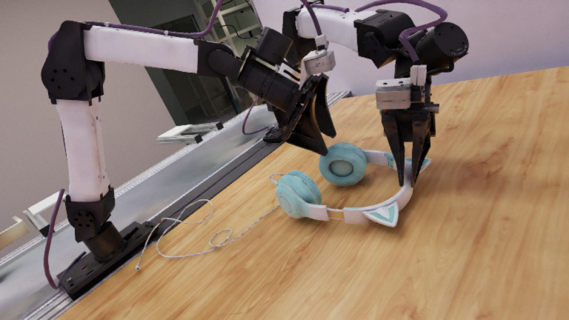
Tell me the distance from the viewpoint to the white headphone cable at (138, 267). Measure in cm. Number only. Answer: 61.5
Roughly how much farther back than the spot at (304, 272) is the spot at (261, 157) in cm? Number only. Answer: 47.0
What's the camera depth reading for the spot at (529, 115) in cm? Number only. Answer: 60.1
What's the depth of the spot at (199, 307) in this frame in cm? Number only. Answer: 47.3
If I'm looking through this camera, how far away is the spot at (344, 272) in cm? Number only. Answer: 42.8
